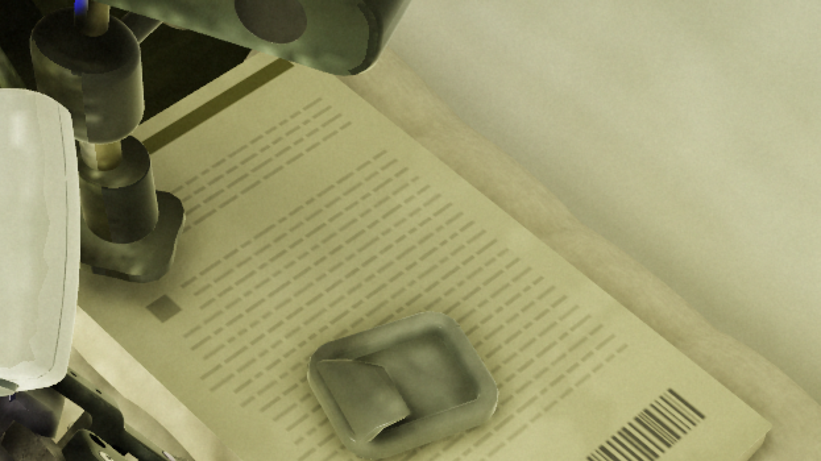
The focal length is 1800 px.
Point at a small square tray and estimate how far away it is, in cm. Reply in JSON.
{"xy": [359, 395], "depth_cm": 54.1}
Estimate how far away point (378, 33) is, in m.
0.437
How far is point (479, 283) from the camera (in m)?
0.591
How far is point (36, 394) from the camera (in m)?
0.487
